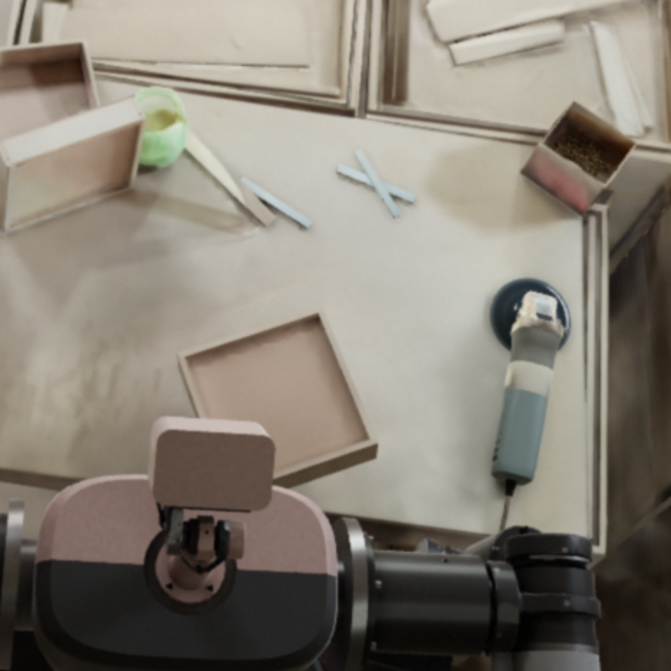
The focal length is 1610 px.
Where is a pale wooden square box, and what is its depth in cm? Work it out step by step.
Position in the image: (306, 361)
Opposite edges: (251, 329), (305, 482)
Size in pixels = √((305 - 251)² + (482 - 329)²) = 162 px
Physical size ≈ 20.8 cm
Distance = focal length × physical size / size in pixels = 1610 × 20.8 / 162 = 206.7 cm
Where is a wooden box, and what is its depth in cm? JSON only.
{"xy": [108, 161], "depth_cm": 225.9}
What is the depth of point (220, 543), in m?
1.466
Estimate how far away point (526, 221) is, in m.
2.416
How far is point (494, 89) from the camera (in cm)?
255.6
